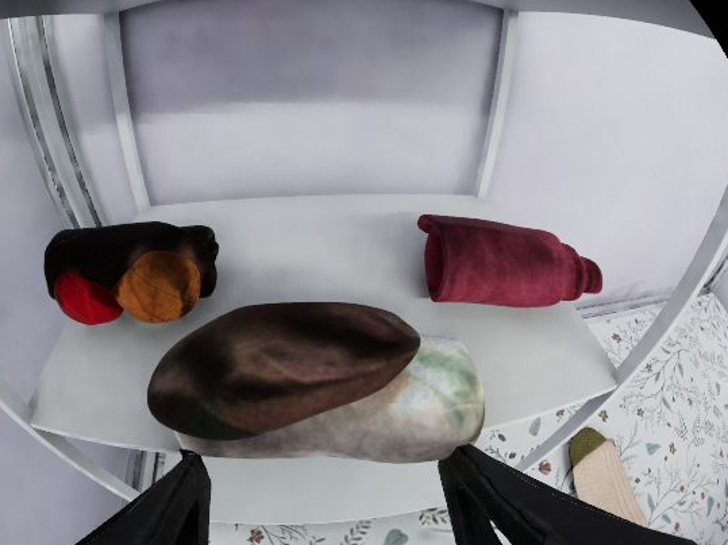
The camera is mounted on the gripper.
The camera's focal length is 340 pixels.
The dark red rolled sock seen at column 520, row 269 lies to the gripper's right.
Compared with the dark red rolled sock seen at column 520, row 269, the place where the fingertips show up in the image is lower.
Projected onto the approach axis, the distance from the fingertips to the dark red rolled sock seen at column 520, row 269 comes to 2 in.
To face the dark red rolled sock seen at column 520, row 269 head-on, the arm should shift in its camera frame up.
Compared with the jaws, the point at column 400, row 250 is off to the right.
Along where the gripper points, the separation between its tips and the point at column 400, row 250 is 5 in.
